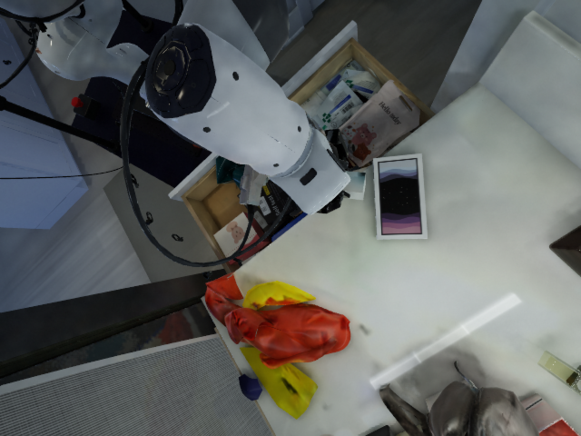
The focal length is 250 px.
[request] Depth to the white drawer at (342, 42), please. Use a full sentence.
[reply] In this image, the depth of the white drawer at (342, 42) is roughly 28.4 inches.
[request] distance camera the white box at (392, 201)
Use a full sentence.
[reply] From the lens, the white box at (392, 201) is about 20.4 inches away.
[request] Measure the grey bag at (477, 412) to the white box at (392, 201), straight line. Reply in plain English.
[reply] Straight-line distance, the grey bag at (477, 412) to the white box at (392, 201): 14.4 inches.
